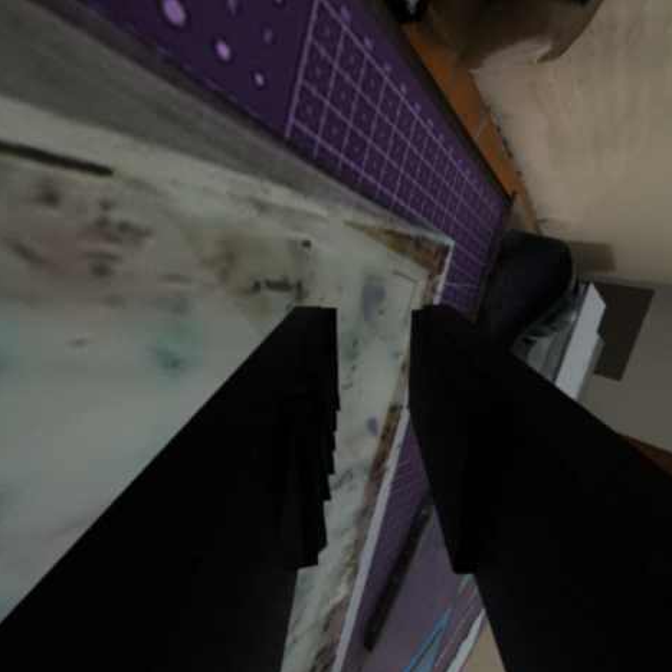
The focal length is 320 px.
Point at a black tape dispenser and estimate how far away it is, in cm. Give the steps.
Pixel: (525, 297)
Edges: (488, 282), (576, 312)
Size in the image = √((576 - 488)² + (312 - 282)²) = 93 px
Real size ≈ 5.5 cm
Depth = focal length · real size / size in the image = 320 · 5.5 / 93 = 18.9 cm
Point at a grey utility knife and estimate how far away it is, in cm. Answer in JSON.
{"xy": [420, 531], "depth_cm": 23.6}
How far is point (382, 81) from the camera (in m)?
0.105
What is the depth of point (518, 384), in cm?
3.9
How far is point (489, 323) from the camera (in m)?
0.206
